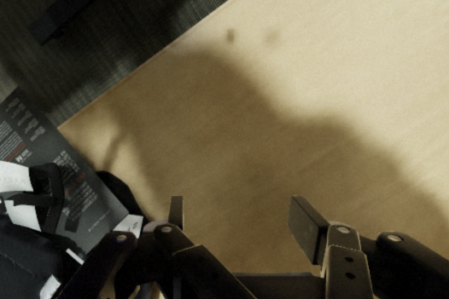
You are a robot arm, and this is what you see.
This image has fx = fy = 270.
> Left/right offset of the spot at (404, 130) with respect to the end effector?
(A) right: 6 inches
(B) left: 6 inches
A
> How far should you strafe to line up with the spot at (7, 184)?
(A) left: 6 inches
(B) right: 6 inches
A
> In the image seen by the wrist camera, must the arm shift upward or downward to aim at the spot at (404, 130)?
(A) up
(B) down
A
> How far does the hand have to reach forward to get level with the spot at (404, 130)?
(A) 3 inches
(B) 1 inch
A
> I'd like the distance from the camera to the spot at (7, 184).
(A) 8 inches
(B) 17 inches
A
